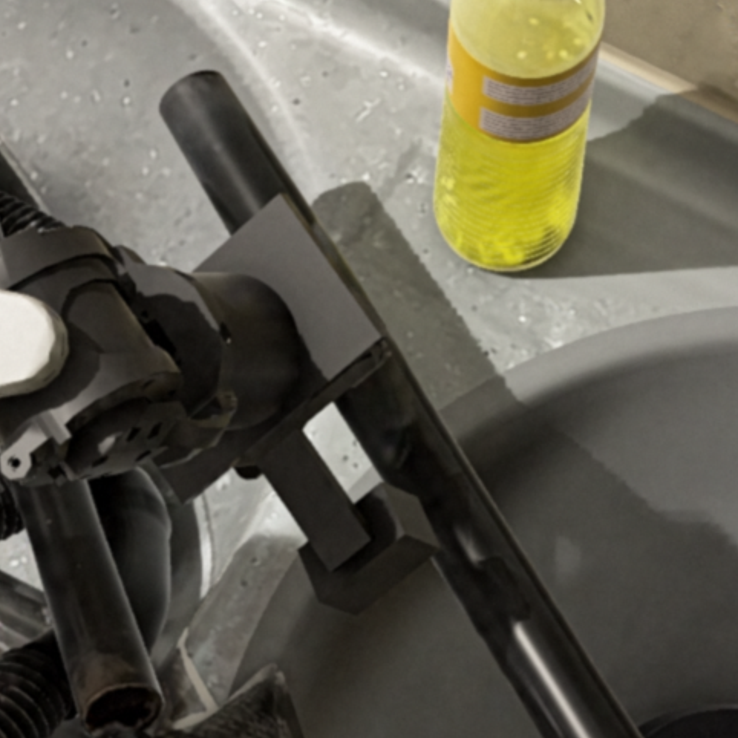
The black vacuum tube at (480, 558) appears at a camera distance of 35.5 in.
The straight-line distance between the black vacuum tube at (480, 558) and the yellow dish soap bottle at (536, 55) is 7.8 in.
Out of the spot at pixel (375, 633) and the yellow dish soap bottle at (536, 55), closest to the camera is the yellow dish soap bottle at (536, 55).
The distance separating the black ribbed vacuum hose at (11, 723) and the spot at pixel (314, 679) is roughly 5.3 in.
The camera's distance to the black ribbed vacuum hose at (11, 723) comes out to 39.0 in.
